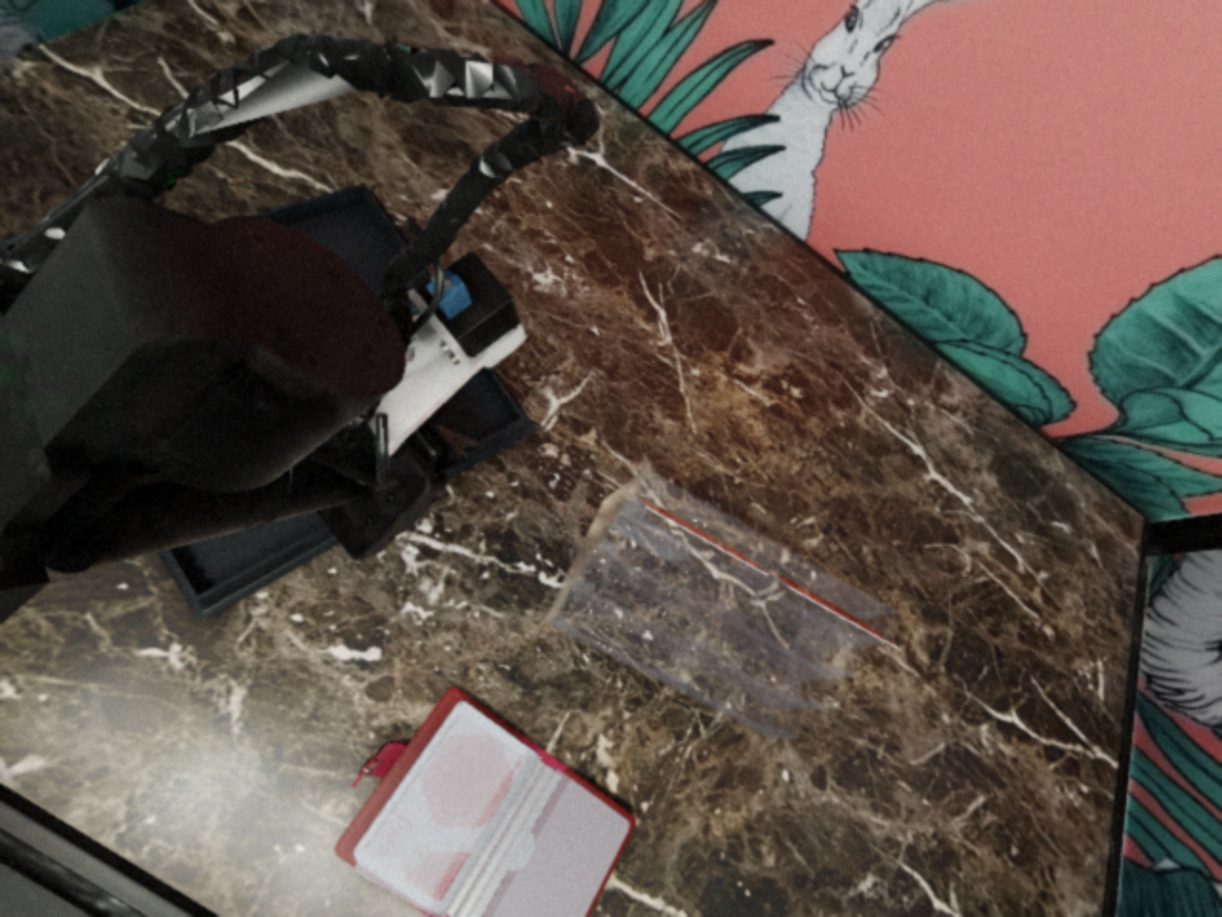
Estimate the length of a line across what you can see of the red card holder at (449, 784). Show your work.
Physical span ≈ 16.5 cm
Edges: (374, 756), (591, 911)
Span in the image = √((591 − 374)² + (911 − 756)²) = 267 px
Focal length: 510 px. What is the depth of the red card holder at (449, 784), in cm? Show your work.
Distance = focal length × physical span ÷ span in the image = 510 × 16.5 ÷ 267 = 31.5 cm
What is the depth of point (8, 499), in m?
0.121
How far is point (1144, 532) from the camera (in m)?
0.633
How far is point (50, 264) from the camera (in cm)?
11.2
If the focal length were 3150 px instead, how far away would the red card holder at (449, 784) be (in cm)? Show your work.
Distance = focal length × physical span ÷ span in the image = 3150 × 16.5 ÷ 267 = 194.7 cm
